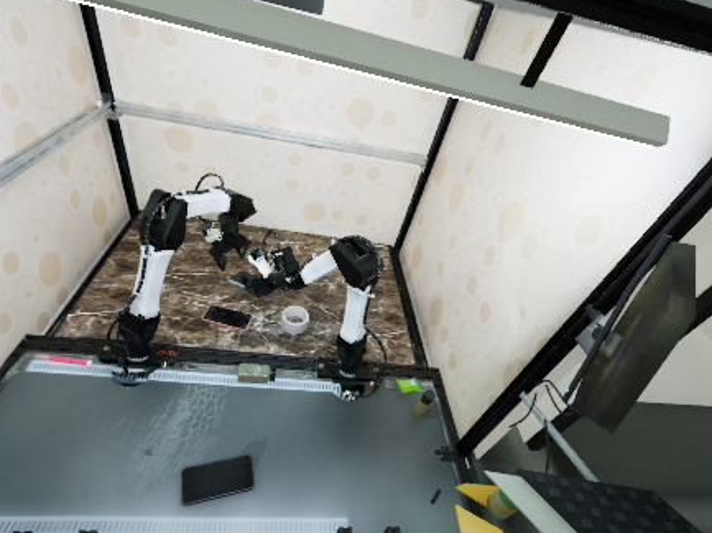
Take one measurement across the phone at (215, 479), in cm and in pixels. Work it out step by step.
Physical size: about 8.2 cm
Endpoints: (212, 462), (220, 498)
Size in pixels = sqrt((220 - 212)^2 + (498 - 462)^2) = 37 px
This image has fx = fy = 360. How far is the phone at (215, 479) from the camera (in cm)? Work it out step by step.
Distance from the camera = focal length * physical size / size in pixels = 360 * 8.2 / 37 = 79.8 cm
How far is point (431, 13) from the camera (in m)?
1.152
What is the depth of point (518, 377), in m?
0.774
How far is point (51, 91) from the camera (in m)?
1.000
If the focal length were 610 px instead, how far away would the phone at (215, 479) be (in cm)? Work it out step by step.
Distance from the camera = focal length * physical size / size in pixels = 610 * 8.2 / 37 = 135.2 cm
